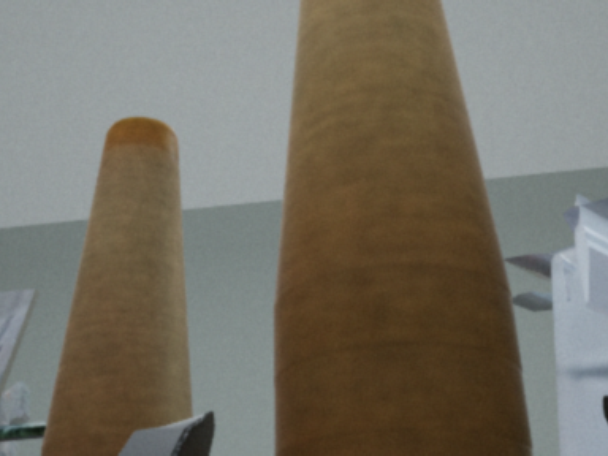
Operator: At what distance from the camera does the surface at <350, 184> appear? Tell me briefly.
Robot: 24.7 cm, roughly.
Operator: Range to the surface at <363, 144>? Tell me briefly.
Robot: Roughly 25.2 cm.
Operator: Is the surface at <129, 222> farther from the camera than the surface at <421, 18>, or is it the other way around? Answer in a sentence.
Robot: That's the surface at <129, 222>.
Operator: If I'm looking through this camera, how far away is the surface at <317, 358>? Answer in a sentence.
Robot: Its depth is about 23.0 cm.
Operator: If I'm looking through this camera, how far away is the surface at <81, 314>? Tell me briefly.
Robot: Close to 42.0 cm.
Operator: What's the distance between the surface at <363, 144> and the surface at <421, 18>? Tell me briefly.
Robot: Roughly 5.4 cm.
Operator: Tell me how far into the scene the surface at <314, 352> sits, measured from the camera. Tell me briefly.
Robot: 23.1 cm or so.
